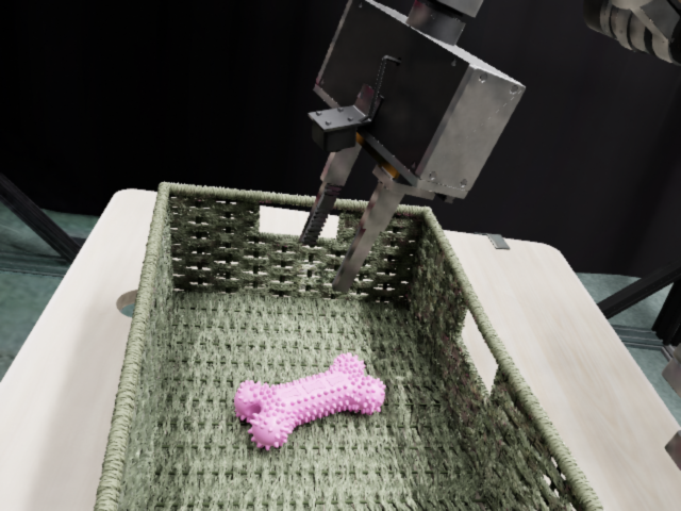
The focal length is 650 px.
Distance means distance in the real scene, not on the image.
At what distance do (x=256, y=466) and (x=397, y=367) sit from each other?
0.17m

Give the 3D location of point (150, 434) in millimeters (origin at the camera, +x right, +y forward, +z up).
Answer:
(-126, 431, -119)

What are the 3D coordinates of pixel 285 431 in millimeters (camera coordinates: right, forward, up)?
(-40, 478, -130)

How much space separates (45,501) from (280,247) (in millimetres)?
306

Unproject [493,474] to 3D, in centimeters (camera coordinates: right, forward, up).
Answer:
(10.9, 46.4, -15.7)

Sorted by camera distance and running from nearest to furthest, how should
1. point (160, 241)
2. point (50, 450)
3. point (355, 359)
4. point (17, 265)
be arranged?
point (50, 450)
point (160, 241)
point (355, 359)
point (17, 265)

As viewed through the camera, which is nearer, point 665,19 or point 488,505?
point 488,505

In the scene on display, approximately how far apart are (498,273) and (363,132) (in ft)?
1.39

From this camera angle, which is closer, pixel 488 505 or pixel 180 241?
pixel 488 505

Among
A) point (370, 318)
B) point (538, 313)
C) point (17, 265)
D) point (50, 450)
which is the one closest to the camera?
point (50, 450)

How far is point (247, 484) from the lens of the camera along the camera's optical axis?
1.496 ft

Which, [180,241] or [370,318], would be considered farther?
[370,318]

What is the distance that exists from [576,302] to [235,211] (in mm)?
427

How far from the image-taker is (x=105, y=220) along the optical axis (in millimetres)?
753

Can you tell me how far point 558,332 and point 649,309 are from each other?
1.57 m

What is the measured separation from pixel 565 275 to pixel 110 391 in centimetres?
57.5

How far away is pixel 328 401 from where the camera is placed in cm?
50.9

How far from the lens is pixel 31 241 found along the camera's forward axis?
183.7 cm

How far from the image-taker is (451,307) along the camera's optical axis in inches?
21.93

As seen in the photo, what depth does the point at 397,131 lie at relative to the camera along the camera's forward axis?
0.41 meters

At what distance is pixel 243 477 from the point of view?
464mm

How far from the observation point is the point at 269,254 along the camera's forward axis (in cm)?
64.2

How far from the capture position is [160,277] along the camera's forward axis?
19.89 inches
